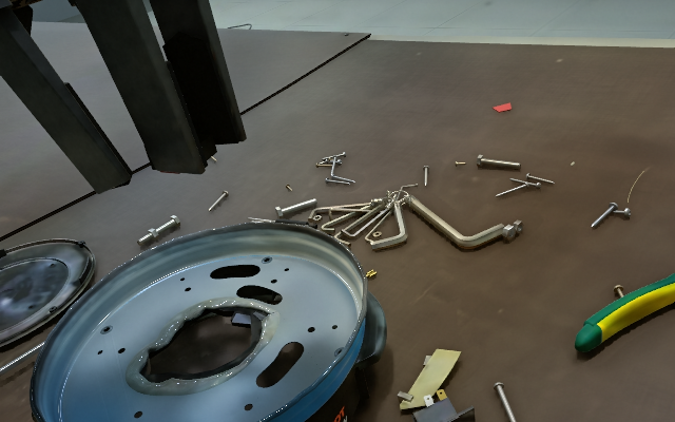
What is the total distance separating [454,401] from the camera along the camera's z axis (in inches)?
15.55

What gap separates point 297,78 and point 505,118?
0.444 meters

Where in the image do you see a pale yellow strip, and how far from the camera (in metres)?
(425,382), 0.406 metres

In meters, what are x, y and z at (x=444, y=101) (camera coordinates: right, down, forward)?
(0.159, -0.162, 0.843)

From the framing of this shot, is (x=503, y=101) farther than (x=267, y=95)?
No

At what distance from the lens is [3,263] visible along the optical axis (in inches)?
26.68

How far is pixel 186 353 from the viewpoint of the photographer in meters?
0.487

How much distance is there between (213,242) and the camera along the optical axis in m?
0.515

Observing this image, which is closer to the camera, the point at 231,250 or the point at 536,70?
the point at 231,250

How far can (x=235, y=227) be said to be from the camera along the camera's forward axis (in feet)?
1.669

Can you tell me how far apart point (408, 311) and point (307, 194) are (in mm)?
258

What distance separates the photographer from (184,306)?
1.527ft

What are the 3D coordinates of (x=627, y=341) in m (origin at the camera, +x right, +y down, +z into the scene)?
(0.209, 0.094, 0.410)

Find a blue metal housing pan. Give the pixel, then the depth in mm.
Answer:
(156, 313), 464 mm

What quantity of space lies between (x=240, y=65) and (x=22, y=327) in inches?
30.64

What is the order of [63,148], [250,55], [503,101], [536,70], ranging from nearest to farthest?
[63,148]
[503,101]
[536,70]
[250,55]

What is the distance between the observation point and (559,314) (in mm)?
445

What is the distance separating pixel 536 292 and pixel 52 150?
0.880 metres

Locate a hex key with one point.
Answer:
(399, 219)

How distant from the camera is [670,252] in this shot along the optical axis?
1.565 feet
